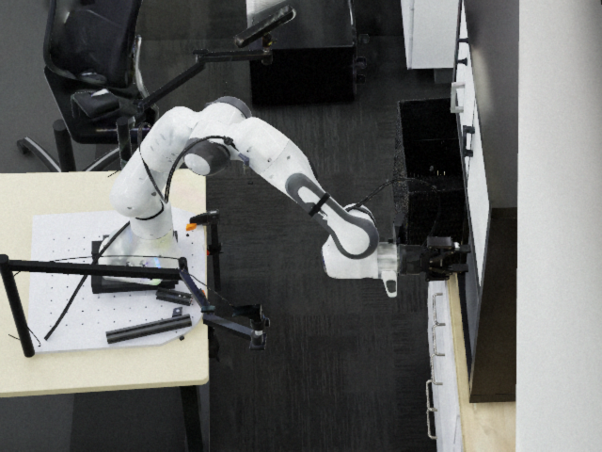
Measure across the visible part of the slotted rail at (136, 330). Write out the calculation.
Actual size ~ 22.5 cm
Opposite edges: (106, 338), (190, 319)
Size in the image = sqrt((190 - 106)**2 + (338 - 319)**2) = 86 px
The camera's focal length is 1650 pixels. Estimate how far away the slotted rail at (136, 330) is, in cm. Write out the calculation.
Depth = focal length * actual size / size in the image = 1650 * 22.5 / 86 = 431.7 cm
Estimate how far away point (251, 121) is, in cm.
383.4
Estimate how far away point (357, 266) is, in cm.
391.6
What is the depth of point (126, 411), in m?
5.11
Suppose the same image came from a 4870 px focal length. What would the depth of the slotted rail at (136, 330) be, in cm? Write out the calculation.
Depth = focal length * actual size / size in the image = 4870 * 22.5 / 86 = 1274.1 cm
